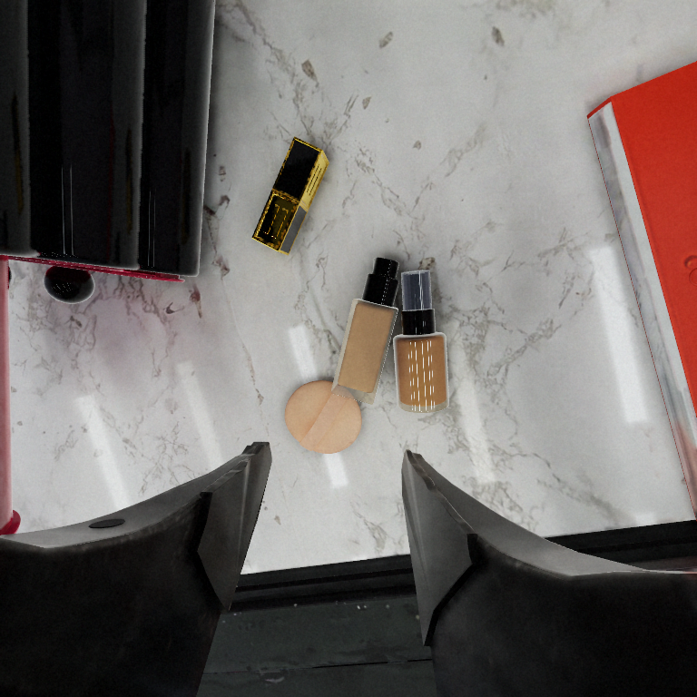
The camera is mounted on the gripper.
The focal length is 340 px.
The brown foundation bottle at (x=423, y=396) or the point at (x=516, y=535), farther from camera?
brown foundation bottle at (x=423, y=396)

Tell me the distance between the camera and the point at (x=376, y=31). Answer in centimetres. Leave out the unit.
23.9

Camera distance of the peach round powder puff at (x=328, y=431), in centimetres? Leave out the unit.
27.4

Which lies at the greater depth: the point at (x=64, y=591) or the point at (x=215, y=450)?
point at (x=215, y=450)

Depth reading at the point at (x=610, y=134), in centimetres? Leave out the unit.
21.4

